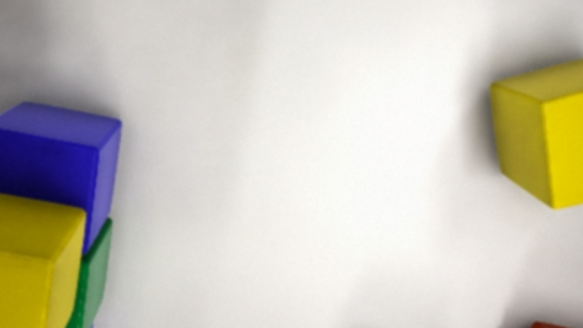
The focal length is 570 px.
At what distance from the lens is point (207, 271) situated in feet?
0.99

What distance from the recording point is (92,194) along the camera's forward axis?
0.23 m

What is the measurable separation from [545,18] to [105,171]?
217mm

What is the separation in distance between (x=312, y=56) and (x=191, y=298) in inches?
5.67

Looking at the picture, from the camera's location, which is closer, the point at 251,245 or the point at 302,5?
the point at 302,5

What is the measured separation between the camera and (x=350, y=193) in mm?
295

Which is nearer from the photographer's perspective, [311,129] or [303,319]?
[311,129]

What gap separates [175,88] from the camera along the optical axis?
27.1cm

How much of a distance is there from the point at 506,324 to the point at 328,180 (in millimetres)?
135

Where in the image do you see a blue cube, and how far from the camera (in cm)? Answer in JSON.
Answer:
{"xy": [28, 145], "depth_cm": 22.3}

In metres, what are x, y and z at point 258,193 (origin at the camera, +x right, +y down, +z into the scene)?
(-0.017, 0.015, 0.291)

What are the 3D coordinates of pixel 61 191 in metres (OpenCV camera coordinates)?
(-0.095, 0.011, 0.230)

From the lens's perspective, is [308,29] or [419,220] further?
[419,220]

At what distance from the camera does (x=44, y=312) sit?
0.629 feet

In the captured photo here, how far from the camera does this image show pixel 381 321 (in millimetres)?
320

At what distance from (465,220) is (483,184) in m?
0.02

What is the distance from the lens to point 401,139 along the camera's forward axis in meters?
0.29

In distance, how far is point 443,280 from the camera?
0.32 metres

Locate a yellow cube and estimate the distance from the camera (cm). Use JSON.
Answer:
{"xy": [548, 131], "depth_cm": 23.9}
